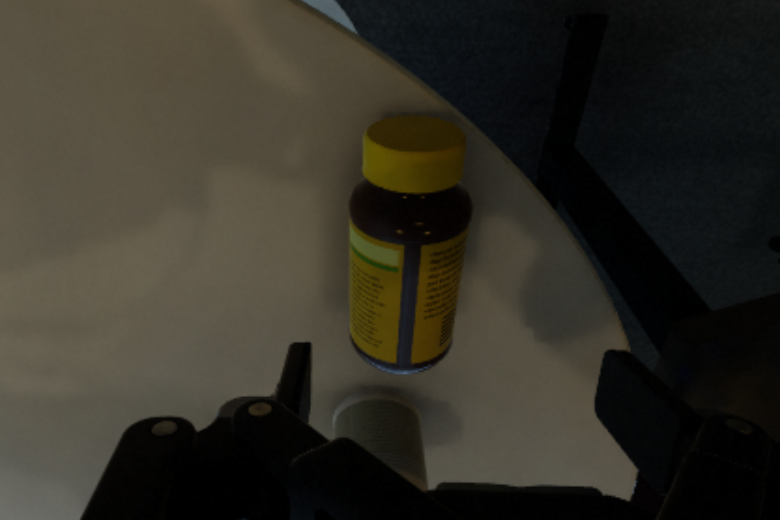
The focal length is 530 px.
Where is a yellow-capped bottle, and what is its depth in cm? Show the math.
Position in the image: (399, 315)
Edge pixels: (350, 274), (461, 279)
Size in the image = sqrt((461 - 350)^2 + (279 - 274)^2) = 111 px
Physical size ≈ 4.7 cm
Depth = focal length * physical size / size in the image = 530 * 4.7 / 111 = 22.4 cm
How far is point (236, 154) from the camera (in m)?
0.229
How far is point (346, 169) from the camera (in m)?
0.233
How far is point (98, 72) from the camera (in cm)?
20.9
